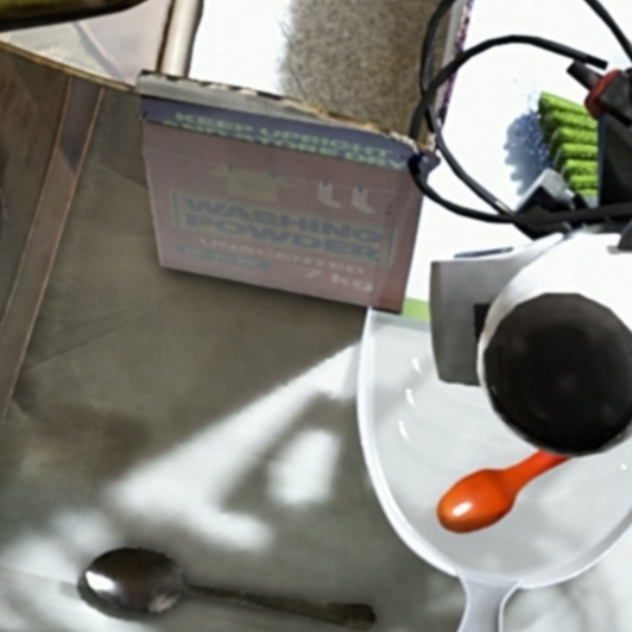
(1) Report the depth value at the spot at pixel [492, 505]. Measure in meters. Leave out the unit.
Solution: 1.27
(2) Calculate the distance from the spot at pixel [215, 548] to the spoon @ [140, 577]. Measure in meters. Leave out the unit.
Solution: 0.05
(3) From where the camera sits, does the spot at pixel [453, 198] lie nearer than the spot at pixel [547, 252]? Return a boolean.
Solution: false
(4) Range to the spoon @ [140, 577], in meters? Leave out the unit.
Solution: 1.25
